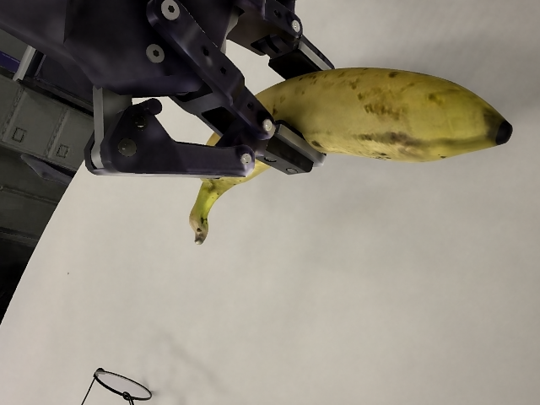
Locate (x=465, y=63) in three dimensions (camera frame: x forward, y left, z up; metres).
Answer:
(0.197, -0.104, 0.074)

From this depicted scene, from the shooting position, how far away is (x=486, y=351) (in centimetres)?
14.9

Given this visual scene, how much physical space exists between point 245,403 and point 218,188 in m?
0.132

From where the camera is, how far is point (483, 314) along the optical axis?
153 millimetres

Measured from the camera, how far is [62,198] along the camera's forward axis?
27.17 inches

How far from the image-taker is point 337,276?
21.2cm

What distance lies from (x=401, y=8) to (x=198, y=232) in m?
0.196

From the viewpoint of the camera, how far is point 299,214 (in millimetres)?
249

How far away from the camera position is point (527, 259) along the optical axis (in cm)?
14.9

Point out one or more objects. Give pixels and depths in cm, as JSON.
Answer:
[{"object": "black wire framed glasses", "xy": [135, 389], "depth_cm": 29.1}, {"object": "banana", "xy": [360, 123], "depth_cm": 14.9}]

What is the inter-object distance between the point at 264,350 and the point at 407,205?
12.3cm

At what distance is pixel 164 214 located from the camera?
38.8 centimetres

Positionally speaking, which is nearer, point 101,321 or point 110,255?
point 101,321

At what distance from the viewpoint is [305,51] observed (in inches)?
7.06

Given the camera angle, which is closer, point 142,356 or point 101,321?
point 142,356

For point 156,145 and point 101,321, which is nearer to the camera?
point 156,145

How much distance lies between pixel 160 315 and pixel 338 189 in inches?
7.85

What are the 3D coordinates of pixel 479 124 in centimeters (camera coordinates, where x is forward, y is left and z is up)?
(12.5, -7.1, 2.6)
